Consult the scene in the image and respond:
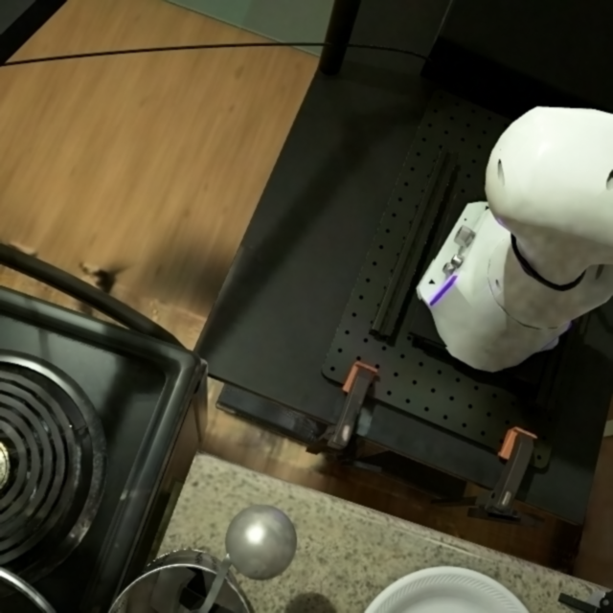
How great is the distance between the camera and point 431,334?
2.723ft

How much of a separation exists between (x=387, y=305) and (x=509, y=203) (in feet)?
1.146

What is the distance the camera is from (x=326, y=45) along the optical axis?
0.911 meters

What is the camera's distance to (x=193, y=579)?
0.651m

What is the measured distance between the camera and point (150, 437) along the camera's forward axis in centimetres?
67.8

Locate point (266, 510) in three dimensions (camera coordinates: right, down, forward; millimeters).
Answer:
(-31, 162, 536)

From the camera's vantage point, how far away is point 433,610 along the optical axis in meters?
0.722

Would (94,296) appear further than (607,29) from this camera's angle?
No

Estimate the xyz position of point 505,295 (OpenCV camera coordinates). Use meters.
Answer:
(0.200, -0.011, 0.683)

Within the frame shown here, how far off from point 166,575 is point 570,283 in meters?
0.474

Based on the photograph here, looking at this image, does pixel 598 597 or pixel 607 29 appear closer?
pixel 598 597

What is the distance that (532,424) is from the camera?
85.3 centimetres

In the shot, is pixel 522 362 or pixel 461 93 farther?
pixel 461 93

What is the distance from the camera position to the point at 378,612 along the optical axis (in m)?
0.697

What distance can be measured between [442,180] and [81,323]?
499mm

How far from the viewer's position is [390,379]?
0.845m

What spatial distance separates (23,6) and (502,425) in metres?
0.685

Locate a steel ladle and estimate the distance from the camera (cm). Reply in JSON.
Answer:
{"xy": [250, 547], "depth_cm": 51.6}
